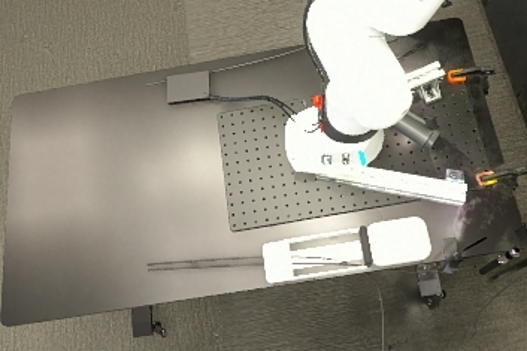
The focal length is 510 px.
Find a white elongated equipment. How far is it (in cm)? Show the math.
Pixel: (409, 241)
Opposite edges: (264, 263), (428, 236)
Apparent size = √((428 − 264)² + (263 − 236)²) = 166 px
True size ≈ 35.6 cm
Distance = focal length × true size / apparent size = 510 × 35.6 / 166 = 109.4 cm
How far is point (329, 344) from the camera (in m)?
1.814
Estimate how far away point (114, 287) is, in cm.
118.0
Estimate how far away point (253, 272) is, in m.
1.156
